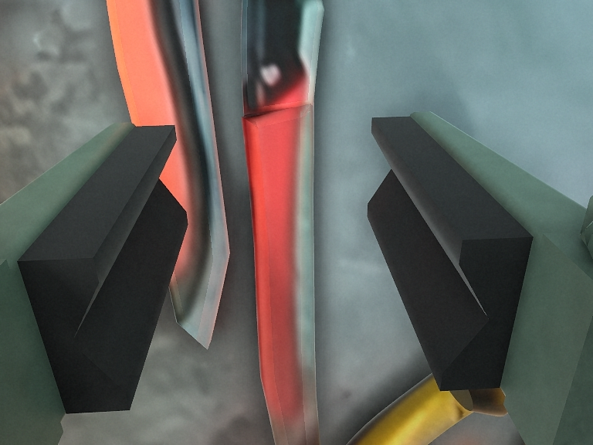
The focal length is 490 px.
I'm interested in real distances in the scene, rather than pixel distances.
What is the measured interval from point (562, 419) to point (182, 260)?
0.088 metres

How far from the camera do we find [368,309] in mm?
133

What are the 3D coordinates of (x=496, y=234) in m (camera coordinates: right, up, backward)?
(0.021, -0.001, -0.052)

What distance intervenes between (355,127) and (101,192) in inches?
3.05

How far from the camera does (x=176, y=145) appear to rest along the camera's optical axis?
0.374 ft

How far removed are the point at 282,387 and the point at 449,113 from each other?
0.081 m

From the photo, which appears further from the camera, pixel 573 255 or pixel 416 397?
pixel 416 397

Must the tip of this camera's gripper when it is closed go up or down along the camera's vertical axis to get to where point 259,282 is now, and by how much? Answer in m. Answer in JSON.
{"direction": "down", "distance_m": 0.024}

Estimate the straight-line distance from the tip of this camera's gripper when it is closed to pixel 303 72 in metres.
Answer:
0.027

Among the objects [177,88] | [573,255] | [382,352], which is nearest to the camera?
[573,255]

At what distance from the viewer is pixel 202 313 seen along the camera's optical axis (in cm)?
11.9

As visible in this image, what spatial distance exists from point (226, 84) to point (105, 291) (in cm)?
7.5

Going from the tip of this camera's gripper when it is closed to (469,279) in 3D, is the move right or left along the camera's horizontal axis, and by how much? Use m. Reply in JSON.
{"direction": "right", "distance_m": 0.023}

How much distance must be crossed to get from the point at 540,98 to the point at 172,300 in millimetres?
107

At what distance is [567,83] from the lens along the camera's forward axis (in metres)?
0.128

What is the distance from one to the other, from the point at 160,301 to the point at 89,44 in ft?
0.257

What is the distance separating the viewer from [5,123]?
4.84 inches

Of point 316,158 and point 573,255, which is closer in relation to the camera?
point 573,255

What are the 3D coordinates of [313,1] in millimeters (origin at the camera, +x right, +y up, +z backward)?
(4, 49, -108)

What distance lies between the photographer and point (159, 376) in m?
0.133

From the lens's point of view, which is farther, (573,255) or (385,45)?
(385,45)

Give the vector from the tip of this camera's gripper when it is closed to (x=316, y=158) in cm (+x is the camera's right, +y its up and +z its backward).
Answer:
(0.9, 0.6, -2.8)

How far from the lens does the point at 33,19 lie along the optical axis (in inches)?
4.74

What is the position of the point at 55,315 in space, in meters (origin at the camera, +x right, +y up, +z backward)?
(-0.026, -0.010, -0.052)

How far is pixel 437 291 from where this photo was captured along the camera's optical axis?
67mm

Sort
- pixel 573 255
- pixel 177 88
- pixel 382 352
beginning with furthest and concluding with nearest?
pixel 382 352 > pixel 177 88 > pixel 573 255

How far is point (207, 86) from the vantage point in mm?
120
